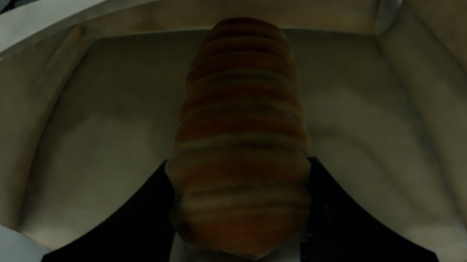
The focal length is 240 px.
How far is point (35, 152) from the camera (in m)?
0.14
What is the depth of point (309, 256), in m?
0.09
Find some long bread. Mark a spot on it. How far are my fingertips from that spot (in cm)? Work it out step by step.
Where the fingertips would meet: at (240, 175), depth ≈ 10.4 cm
Long bread: at (239, 64), depth ≈ 11.3 cm
Forward = object depth − fingertip depth = 11.3 − 10.4 = 0.9 cm
Right of the fingertips ≈ -0.1 cm
Down from the fingertips ≈ -5.1 cm
Distance = √(forward² + right² + down²) = √(0.9² + (-0.1)² + (-5.1)²) = 5.2 cm
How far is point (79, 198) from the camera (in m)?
0.12
